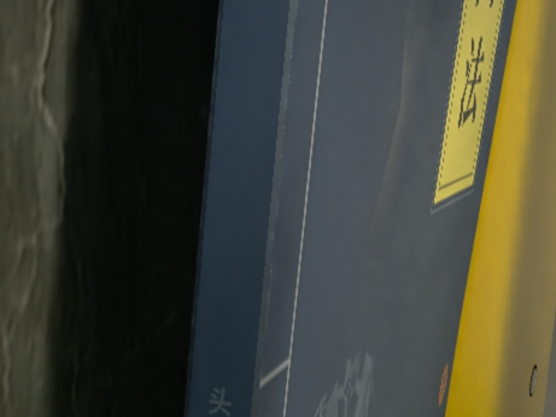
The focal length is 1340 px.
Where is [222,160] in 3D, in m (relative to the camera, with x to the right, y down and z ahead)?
(-0.005, -0.004, 0.126)

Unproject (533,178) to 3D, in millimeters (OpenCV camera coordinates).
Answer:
(70, -8, 371)

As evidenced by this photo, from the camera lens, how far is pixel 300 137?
131 millimetres

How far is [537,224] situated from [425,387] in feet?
0.546

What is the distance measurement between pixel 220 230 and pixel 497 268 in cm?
22.0

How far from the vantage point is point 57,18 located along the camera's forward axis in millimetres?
145

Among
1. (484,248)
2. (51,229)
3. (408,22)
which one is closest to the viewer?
(51,229)

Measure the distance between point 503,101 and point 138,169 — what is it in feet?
0.543

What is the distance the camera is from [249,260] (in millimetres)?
126

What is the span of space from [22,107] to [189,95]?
0.140ft

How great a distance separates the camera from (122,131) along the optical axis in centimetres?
16.3

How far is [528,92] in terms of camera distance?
13.64 inches

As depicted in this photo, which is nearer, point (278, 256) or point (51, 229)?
point (278, 256)

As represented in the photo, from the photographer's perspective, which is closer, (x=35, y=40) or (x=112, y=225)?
(x=35, y=40)

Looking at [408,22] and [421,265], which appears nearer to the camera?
[408,22]

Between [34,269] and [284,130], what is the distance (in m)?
0.038

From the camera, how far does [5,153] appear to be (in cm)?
13.9

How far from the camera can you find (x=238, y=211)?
0.413 feet

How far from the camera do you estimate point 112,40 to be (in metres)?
0.158

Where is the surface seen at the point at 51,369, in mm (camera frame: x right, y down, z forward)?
(-26, 19, 154)

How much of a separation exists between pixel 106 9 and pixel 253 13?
0.037 m

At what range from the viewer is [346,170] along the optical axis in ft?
0.496

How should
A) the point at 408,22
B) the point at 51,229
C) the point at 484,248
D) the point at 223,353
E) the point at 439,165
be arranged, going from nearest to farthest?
the point at 223,353 → the point at 51,229 → the point at 408,22 → the point at 439,165 → the point at 484,248
